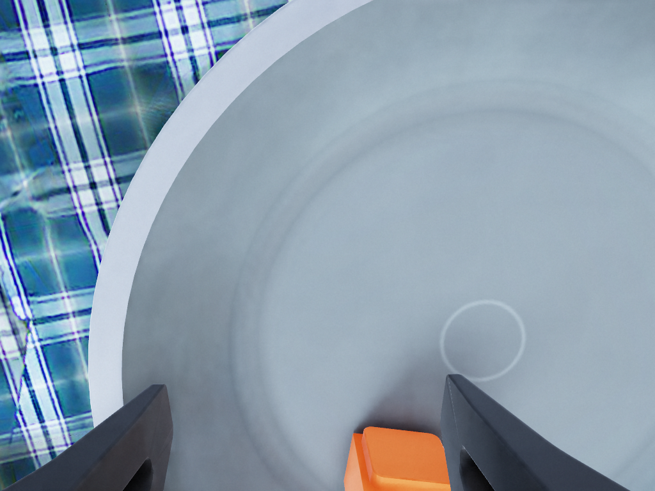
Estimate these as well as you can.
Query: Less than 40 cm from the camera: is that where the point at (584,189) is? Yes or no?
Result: yes
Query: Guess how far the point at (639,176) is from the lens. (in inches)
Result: Its depth is about 6.6 in.
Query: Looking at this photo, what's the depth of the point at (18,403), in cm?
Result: I'd estimate 17.8 cm.
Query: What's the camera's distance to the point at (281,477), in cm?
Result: Approximately 18.1 cm.
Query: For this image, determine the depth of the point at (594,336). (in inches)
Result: Somewhere near 7.1 in.
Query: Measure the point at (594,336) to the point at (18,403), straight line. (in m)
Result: Straight line: 0.196 m.
